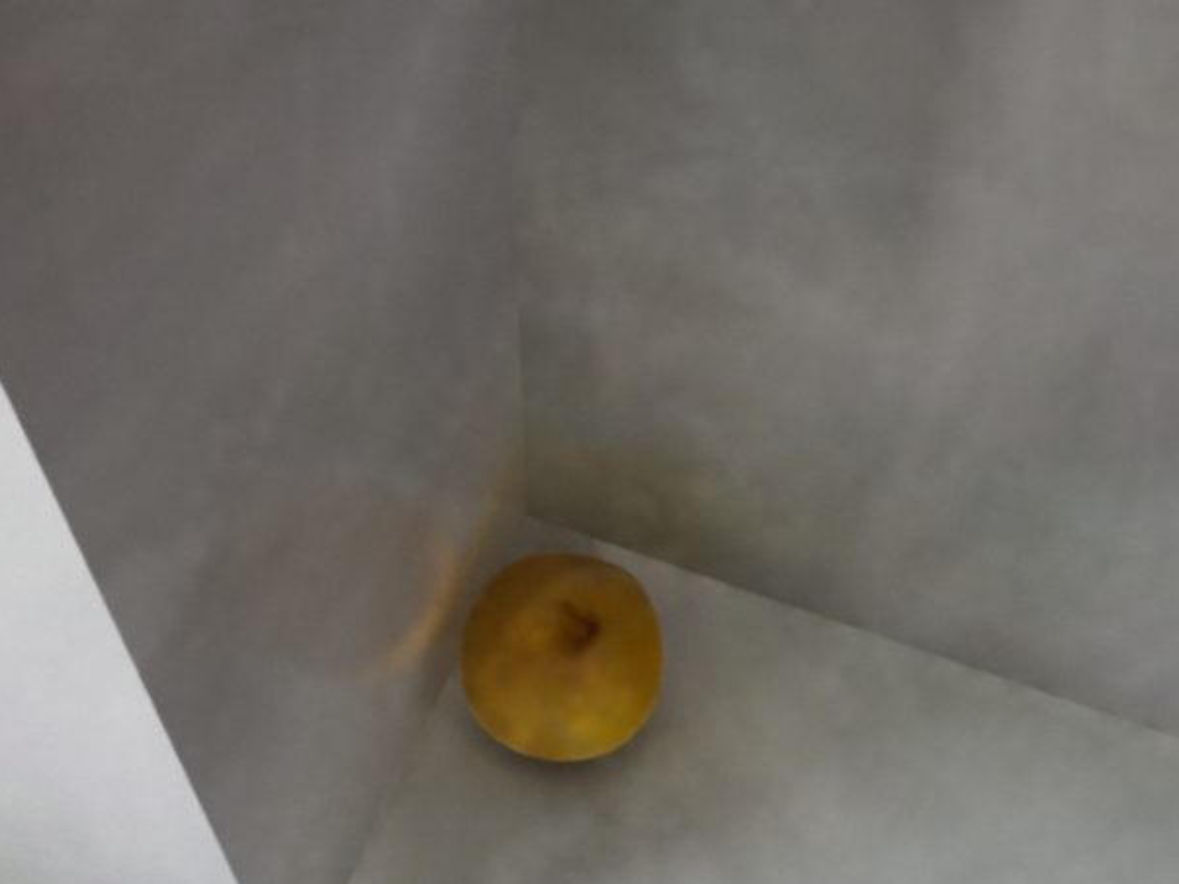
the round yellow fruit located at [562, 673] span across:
7.5 cm
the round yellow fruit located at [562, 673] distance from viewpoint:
69.9 cm
